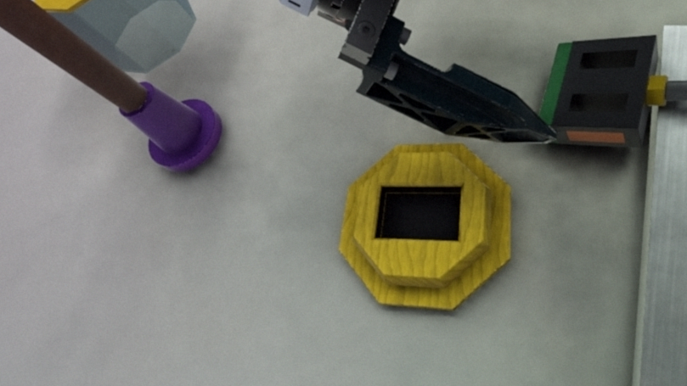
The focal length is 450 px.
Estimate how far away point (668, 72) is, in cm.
19.5
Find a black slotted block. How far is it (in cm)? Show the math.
Pixel: (590, 94)
Edge pixels: (636, 36), (636, 147)
Span in pixels = 147 - 36 = 111 px
Actual span ≈ 4.9 cm
Distance from the camera = focal length · actual span / span in pixels = 450 · 4.9 / 111 = 19.9 cm
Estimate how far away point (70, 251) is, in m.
0.270
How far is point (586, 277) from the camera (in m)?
0.185
